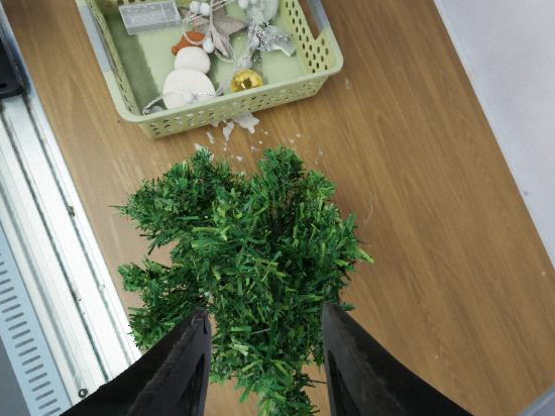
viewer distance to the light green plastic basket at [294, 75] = 17.9 inches
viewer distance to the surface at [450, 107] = 20.5 inches
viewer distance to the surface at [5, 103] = 14.3 inches
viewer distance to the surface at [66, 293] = 13.8 inches
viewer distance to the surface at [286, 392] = 5.6 inches
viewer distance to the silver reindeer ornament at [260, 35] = 17.0 inches
